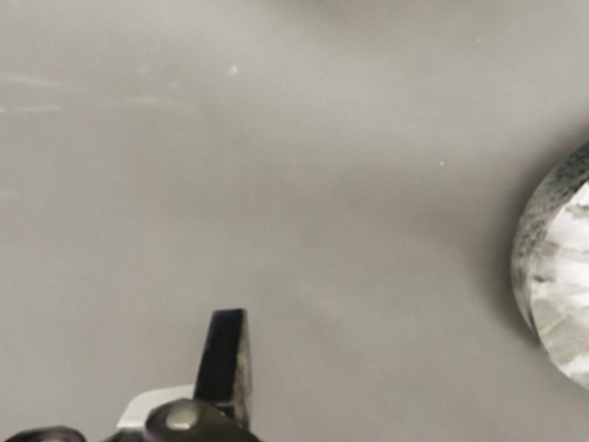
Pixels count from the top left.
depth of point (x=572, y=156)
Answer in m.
0.186 meters
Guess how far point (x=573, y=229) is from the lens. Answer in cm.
17.5 centimeters
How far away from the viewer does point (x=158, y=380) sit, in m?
0.210 meters
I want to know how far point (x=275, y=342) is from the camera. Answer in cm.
20.6 centimeters
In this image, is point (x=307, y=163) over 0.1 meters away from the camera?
yes
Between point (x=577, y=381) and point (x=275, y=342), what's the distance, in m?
0.079 meters
